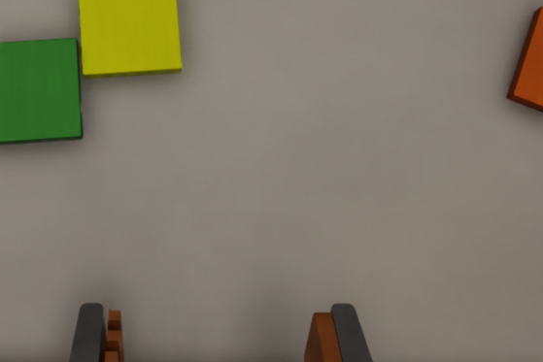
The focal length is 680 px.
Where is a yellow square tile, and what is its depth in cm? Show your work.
Pixel: (122, 33)
Endpoints: (79, 29), (178, 22)
Span in pixels = sqrt((178 - 79)^2 + (29 - 22)^2) = 99 px
Real span ≈ 2.5 cm
Distance from the camera = focal length * real span / span in pixels = 680 * 2.5 / 99 = 17.2 cm
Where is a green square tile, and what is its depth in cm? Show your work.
Pixel: (22, 113)
Endpoints: (25, 40), (32, 142)
Span in pixels = sqrt((32 - 25)^2 + (142 - 40)^2) = 102 px
Real span ≈ 2.6 cm
Distance from the camera = focal length * real span / span in pixels = 680 * 2.6 / 102 = 17.3 cm
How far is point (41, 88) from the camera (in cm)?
16.8
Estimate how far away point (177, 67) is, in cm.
16.9
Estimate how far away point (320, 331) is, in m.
0.11
